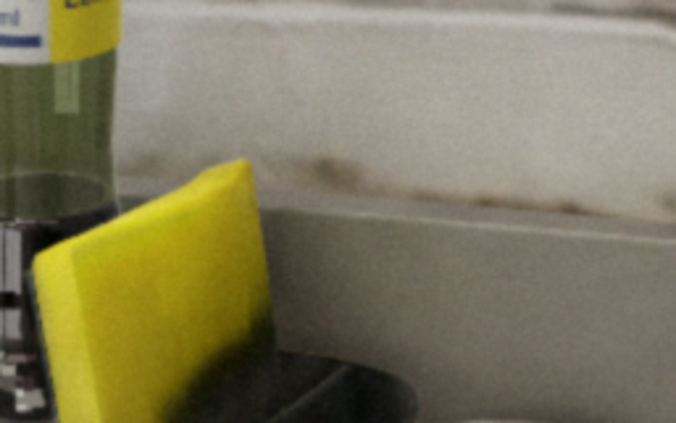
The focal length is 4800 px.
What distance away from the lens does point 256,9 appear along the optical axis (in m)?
1.785

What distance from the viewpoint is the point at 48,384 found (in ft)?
5.104

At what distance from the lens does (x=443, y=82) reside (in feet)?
5.803

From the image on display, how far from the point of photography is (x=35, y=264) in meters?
1.548

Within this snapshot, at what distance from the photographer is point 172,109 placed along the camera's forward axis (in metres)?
1.805

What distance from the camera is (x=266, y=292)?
1.629 metres

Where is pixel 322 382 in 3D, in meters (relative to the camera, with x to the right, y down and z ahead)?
(-0.005, 0.058, 1.639)

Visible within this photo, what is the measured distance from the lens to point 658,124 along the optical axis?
1.745 m

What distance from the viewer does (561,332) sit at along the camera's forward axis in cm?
163.1

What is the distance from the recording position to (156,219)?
1.563 meters

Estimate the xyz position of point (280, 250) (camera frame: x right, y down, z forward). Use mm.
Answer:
(-20, 14, 1660)
